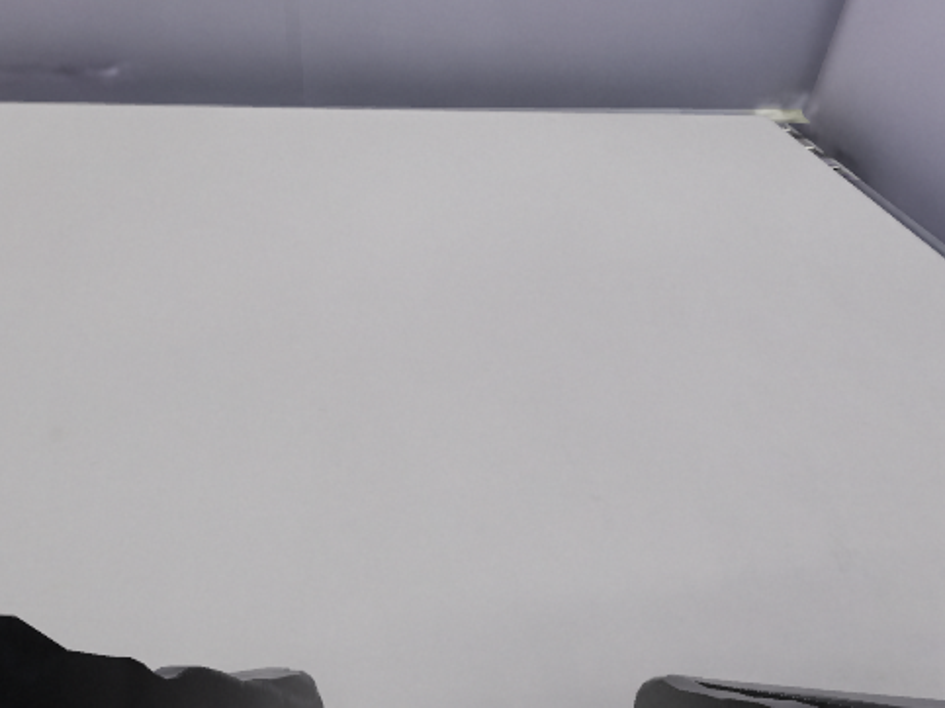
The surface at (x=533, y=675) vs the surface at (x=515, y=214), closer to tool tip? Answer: The surface at (x=533, y=675).
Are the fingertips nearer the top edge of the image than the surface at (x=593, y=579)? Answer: No.
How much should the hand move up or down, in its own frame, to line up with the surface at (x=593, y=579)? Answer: Down: 52 millimeters.
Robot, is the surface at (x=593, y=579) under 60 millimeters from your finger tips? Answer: No.
